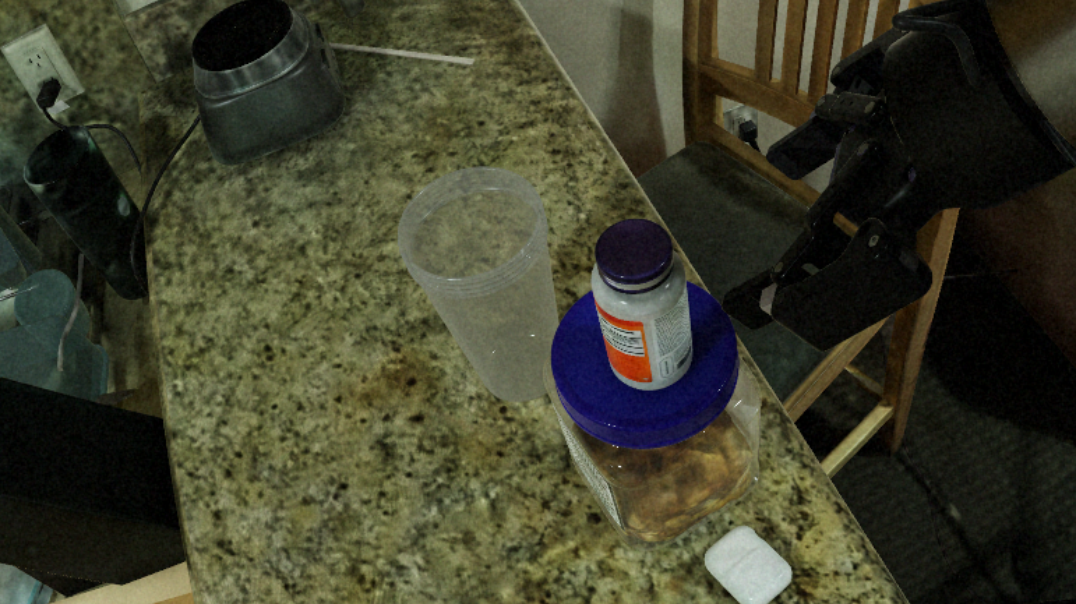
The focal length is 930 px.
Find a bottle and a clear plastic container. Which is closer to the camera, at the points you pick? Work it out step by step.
Bottle: pixel (638, 342), depth ≈ 49.2 cm
Clear plastic container: pixel (490, 262), depth ≈ 71.3 cm
Depths: 49.2 < 71.3
Answer: bottle
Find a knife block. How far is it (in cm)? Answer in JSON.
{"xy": [67, 459], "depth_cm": 67.0}
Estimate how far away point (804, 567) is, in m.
0.629
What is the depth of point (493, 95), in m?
0.980
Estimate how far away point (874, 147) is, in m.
0.348
